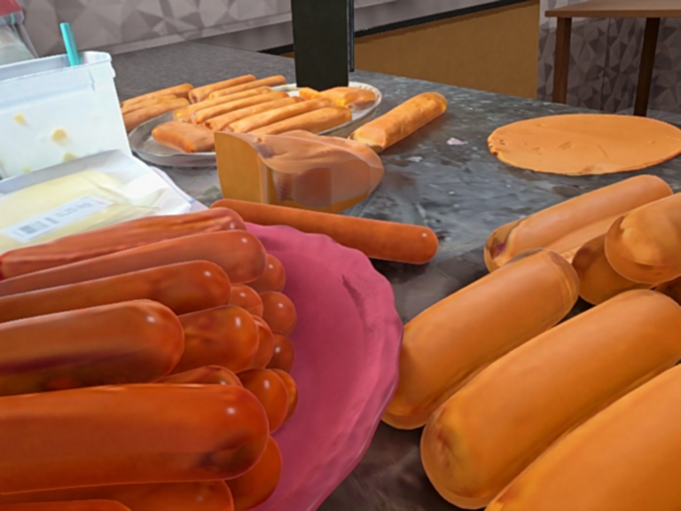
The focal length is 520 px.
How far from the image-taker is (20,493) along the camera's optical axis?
5.55 inches

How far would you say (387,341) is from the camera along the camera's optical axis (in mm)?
178

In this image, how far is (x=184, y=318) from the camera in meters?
0.171

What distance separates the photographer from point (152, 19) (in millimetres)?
1829

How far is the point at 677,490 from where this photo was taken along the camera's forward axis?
13.4cm

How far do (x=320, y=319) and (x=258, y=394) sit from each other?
2.67 inches

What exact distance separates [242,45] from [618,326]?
147.9cm

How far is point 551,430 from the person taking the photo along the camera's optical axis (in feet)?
0.526

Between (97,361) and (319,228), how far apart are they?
162mm

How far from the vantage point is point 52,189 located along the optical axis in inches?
15.69

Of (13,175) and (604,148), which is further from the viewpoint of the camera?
(13,175)

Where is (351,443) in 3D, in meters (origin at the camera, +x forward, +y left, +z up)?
(0.141, -0.003, -0.051)

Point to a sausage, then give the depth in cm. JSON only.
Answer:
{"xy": [114, 444], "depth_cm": 12.0}

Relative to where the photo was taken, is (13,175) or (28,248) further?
(13,175)

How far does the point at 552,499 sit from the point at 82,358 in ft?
0.419

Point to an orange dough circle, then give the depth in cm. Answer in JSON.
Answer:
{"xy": [607, 138], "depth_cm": 41.6}

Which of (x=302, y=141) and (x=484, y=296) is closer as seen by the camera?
(x=484, y=296)

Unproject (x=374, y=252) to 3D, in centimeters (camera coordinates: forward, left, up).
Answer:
(28.2, -1.9, 0.2)

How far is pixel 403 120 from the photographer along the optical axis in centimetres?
49.7
